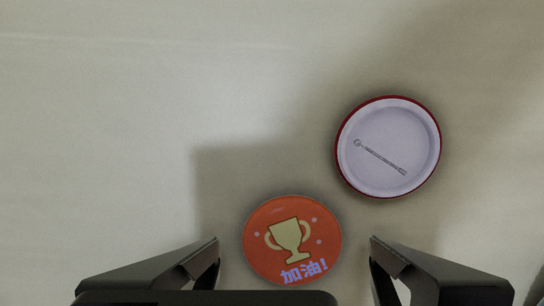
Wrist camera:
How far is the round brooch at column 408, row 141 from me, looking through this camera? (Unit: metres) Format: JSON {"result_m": 0.173}
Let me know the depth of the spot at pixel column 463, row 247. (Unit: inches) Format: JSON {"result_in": 7.6}
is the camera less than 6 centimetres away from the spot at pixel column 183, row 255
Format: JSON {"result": false}
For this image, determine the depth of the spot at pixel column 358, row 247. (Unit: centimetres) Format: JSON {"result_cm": 19.5}
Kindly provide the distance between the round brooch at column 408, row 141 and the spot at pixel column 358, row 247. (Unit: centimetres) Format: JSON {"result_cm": 6.2}
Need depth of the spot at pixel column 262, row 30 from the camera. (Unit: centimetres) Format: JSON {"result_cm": 16.8}
